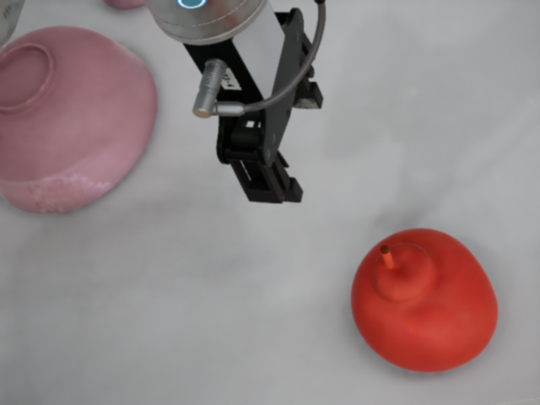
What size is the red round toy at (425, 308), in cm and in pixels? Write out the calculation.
Actual size ≈ 8.3 cm
Opposite edges: (389, 235), (455, 367)
Apparent size = √((455 - 389)² + (367 - 235)²) = 148 px
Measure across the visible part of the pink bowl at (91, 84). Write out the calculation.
Actual size ≈ 13.3 cm
Opposite edges: (78, 27), (78, 207)
Apparent size = 207 - 27 = 180 px
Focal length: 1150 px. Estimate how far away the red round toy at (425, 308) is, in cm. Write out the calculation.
Distance from the camera = focal length × actual size / apparent size = 1150 × 8.3 / 148 = 64.5 cm
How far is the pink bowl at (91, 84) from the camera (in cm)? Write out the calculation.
Distance from the camera = focal length × actual size / apparent size = 1150 × 13.3 / 180 = 85.0 cm
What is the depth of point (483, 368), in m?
0.669
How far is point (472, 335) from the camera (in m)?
0.635
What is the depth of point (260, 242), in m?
0.769
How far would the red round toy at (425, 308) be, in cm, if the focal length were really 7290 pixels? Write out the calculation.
Distance from the camera = focal length × actual size / apparent size = 7290 × 8.3 / 148 = 408.8 cm
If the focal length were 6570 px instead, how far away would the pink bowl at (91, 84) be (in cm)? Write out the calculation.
Distance from the camera = focal length × actual size / apparent size = 6570 × 13.3 / 180 = 485.4 cm
